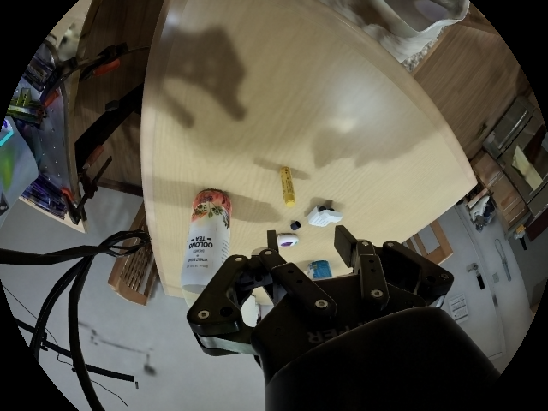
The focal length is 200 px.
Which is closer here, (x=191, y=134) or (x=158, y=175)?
(x=191, y=134)

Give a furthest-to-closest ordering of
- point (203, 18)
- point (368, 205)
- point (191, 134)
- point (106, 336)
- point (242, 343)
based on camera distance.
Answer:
1. point (106, 336)
2. point (368, 205)
3. point (191, 134)
4. point (203, 18)
5. point (242, 343)

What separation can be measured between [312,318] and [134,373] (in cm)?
129.6

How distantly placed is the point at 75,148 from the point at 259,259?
1.961 ft

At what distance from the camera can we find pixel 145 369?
0.638m

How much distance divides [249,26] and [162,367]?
53.41 inches

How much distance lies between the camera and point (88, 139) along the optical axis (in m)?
0.358

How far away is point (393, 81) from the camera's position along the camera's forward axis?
17.4cm

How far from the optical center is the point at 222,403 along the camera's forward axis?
68.2 cm

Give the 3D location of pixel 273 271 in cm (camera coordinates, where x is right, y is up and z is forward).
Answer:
(0.0, -3.5, 9.9)

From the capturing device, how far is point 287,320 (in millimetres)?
70

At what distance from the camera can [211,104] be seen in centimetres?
19.4

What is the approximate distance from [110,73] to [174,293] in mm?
1261

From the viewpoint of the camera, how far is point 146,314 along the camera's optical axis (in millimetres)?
848

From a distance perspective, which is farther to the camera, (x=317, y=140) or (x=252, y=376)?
(x=252, y=376)

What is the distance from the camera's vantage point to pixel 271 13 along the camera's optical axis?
120mm

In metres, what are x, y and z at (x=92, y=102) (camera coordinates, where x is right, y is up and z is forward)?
(-1.086, 0.616, 0.682)
